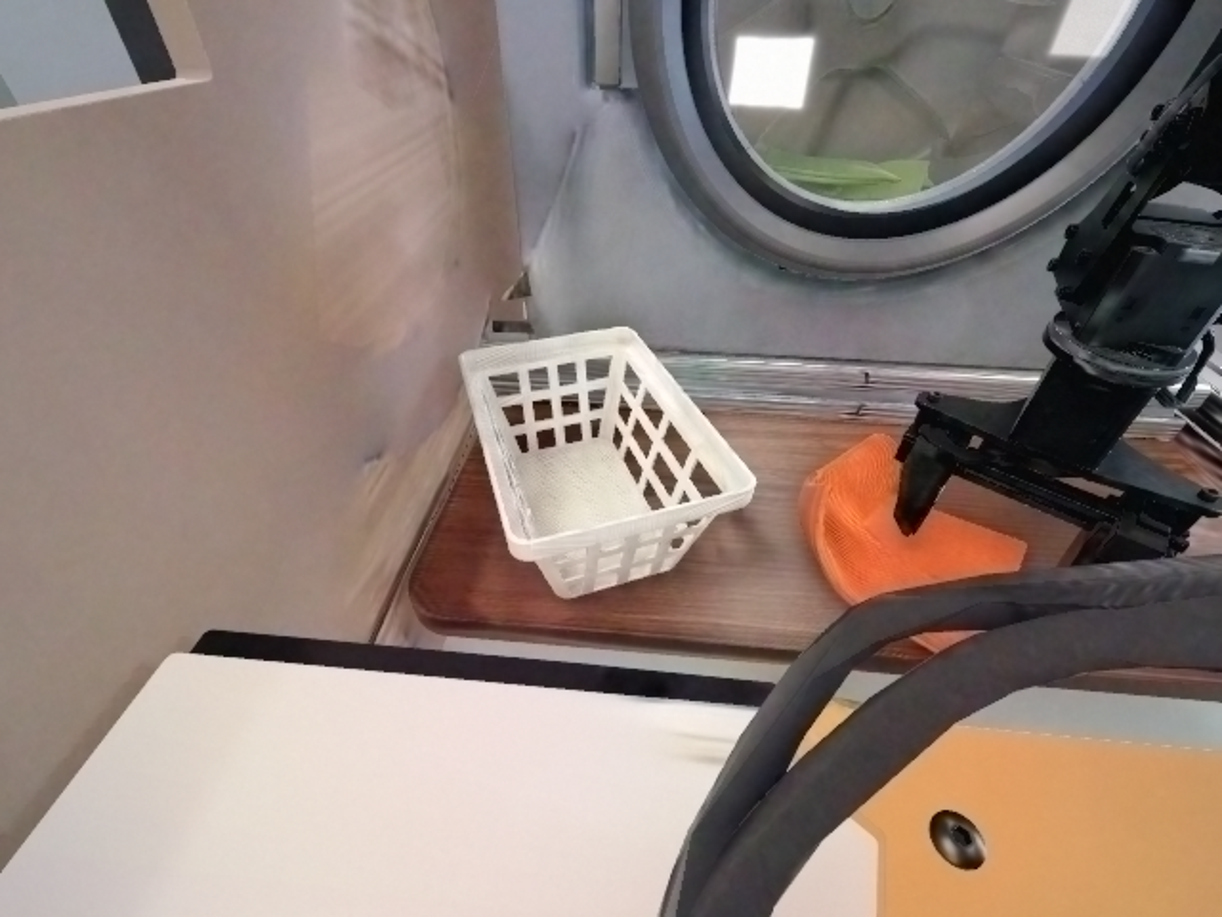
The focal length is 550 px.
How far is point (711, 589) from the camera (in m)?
0.26
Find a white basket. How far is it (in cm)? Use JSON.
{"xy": [569, 488], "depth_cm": 30.7}
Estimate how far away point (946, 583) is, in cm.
6.6
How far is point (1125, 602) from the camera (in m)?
0.06
